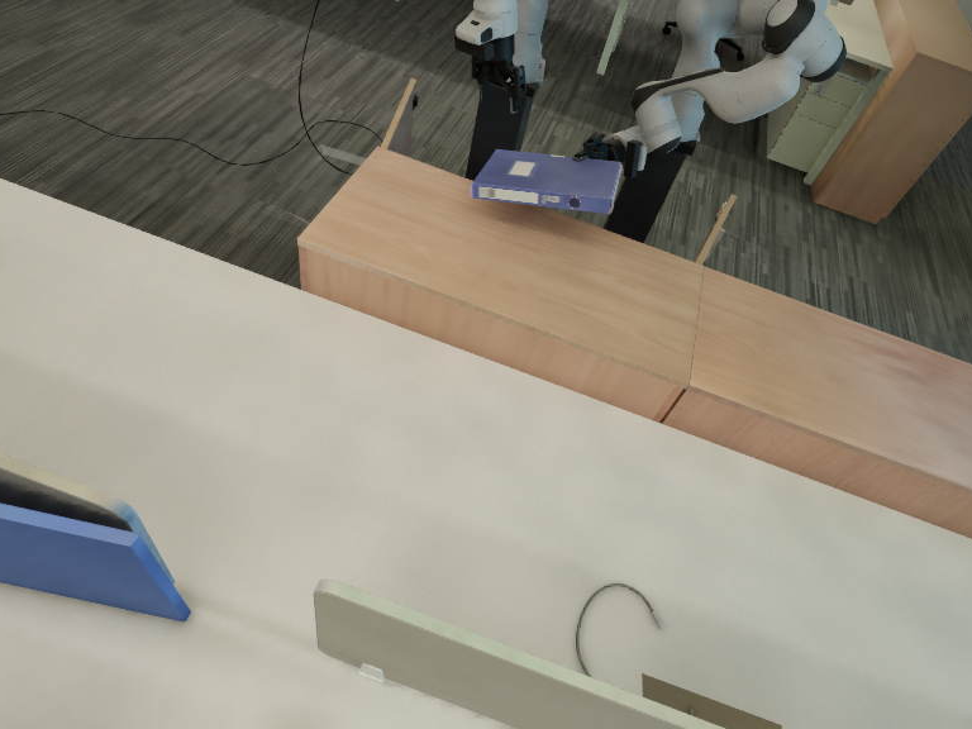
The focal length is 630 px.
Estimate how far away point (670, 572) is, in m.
1.218
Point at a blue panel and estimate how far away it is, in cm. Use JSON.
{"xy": [39, 561], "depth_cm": 84.7}
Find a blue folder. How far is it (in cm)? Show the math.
Pixel: (542, 179)
Endpoints: (479, 172), (617, 188)
Size in the image = sqrt((617 - 479)^2 + (188 - 172)^2) = 139 px
Physical size: about 32.4 cm
Distance = focal length * physical size / size in the image = 630 * 32.4 / 139 = 146.8 cm
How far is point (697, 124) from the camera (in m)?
1.816
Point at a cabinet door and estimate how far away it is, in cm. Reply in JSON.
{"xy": [400, 130], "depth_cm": 181.2}
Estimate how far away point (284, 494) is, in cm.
115.0
